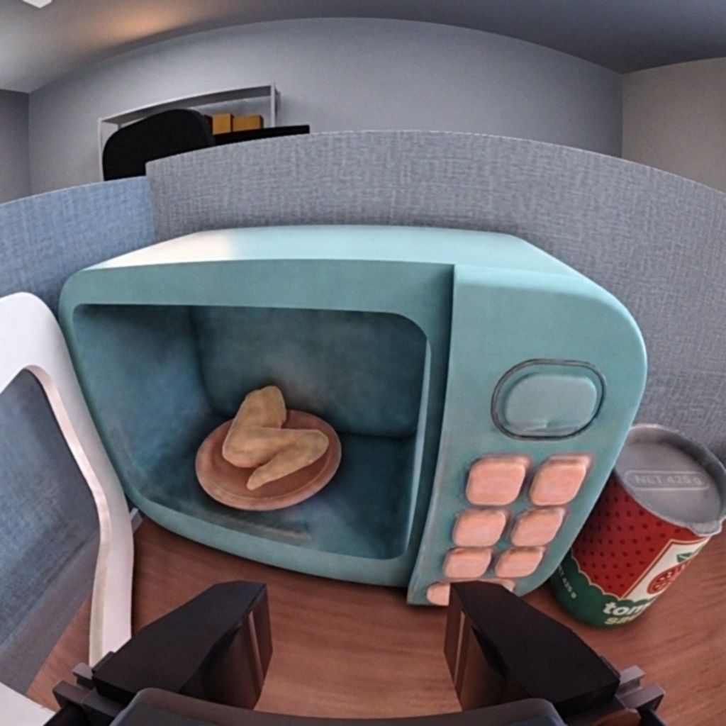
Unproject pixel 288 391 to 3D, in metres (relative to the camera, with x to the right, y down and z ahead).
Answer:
(-0.046, 0.018, 0.226)

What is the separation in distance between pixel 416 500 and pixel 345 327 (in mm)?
104

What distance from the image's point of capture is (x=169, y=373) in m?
0.199

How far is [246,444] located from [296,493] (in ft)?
0.120

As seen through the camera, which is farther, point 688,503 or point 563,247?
point 563,247

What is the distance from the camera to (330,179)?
0.552 ft

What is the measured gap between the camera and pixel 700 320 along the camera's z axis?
15.7 cm

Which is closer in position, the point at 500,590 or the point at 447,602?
the point at 500,590

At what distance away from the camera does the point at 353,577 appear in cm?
15.8

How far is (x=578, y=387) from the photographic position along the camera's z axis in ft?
0.280

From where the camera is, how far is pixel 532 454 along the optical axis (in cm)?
9.8

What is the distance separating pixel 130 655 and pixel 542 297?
0.354ft

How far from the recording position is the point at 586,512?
108 mm

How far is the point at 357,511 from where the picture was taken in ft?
0.569

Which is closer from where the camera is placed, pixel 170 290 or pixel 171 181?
pixel 170 290

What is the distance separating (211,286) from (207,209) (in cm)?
11.2

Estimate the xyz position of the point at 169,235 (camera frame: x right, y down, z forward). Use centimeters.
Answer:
(-11.8, -7.8, 19.6)

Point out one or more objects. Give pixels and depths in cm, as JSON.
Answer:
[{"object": "chicken wing", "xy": [288, 451], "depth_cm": 17.5}]
